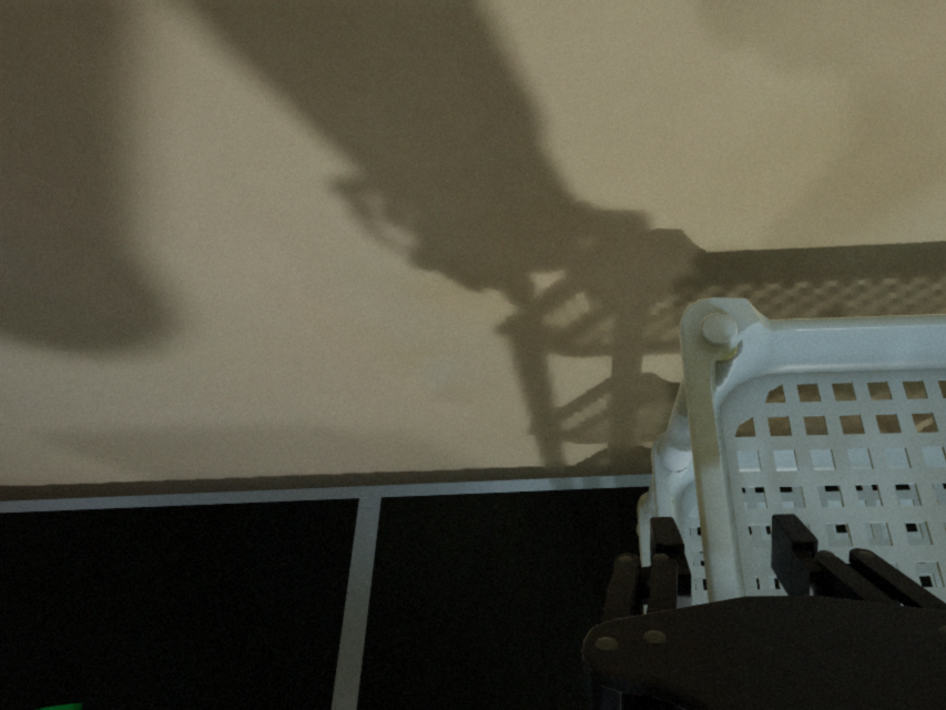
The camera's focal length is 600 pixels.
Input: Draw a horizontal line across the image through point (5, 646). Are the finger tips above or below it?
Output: above
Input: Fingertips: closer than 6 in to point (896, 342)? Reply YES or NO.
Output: YES
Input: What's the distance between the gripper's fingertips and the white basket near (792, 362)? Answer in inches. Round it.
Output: 4 in
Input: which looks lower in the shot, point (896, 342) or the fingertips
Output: the fingertips
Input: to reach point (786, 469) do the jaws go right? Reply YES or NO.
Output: YES
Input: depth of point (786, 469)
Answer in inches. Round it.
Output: 15 in
